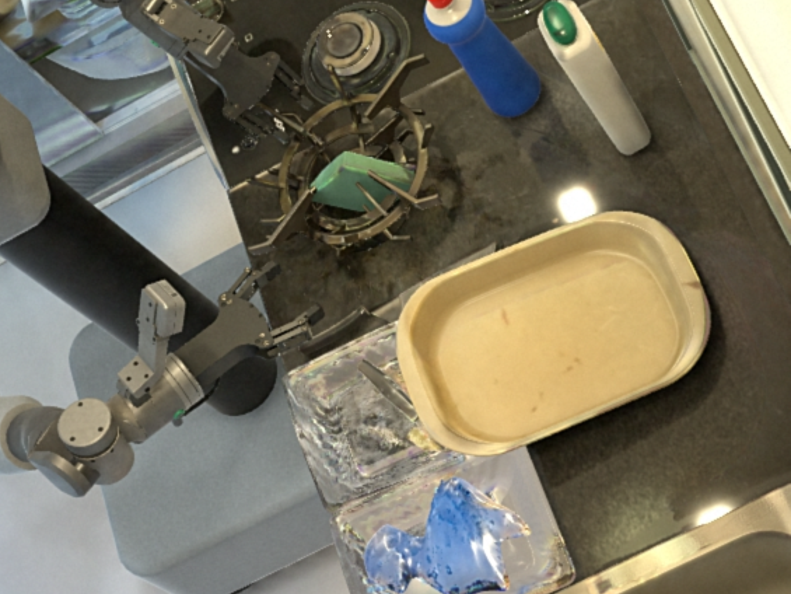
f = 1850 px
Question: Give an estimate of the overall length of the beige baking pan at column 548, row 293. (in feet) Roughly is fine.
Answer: 1

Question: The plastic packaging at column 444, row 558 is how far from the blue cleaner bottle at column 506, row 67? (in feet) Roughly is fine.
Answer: 2

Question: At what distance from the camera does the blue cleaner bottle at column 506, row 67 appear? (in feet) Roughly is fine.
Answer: 7

